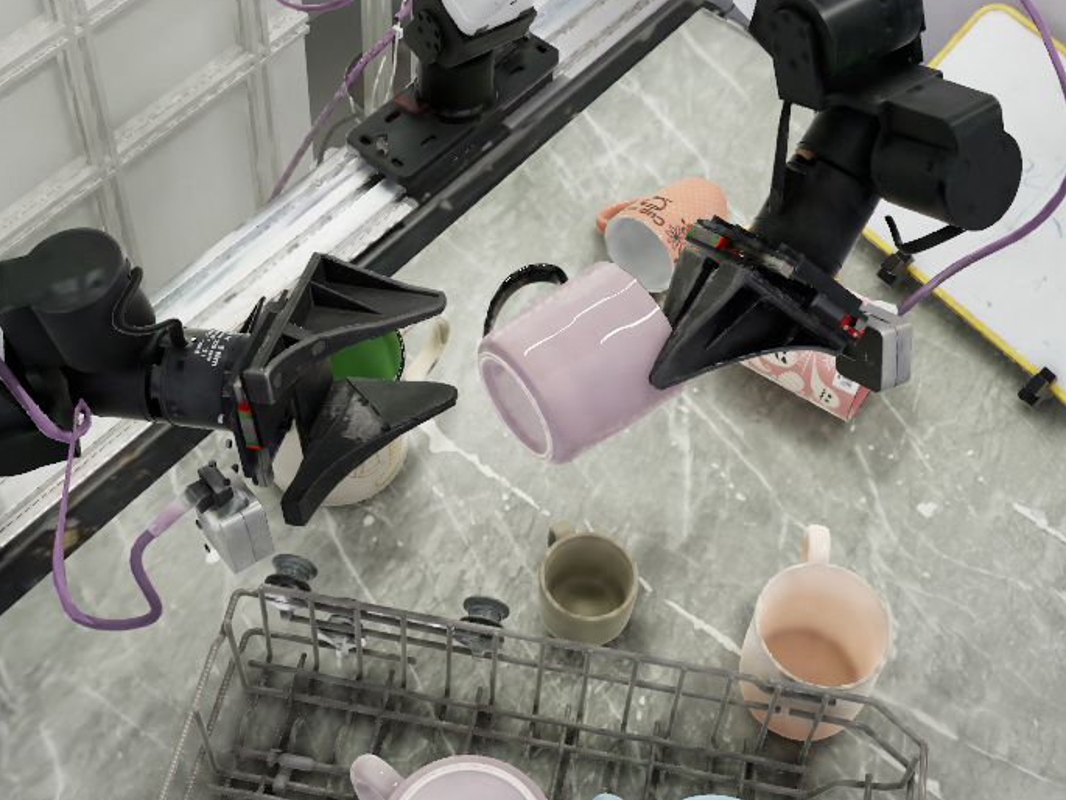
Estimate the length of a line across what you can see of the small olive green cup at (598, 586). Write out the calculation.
True span ≈ 6.5 cm
Endpoints: (538, 574), (636, 595)
Span in pixels = √((636 - 538)² + (595 - 574)²) = 100 px
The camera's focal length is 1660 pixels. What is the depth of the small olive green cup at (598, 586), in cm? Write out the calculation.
Depth = focal length · true span / span in pixels = 1660 · 6.5 / 100 = 107.9 cm
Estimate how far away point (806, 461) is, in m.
1.219
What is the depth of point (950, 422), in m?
1.253
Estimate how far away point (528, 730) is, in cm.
106.9
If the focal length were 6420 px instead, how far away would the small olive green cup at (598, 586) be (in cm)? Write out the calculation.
Depth = focal length · true span / span in pixels = 6420 · 6.5 / 100 = 417.3 cm
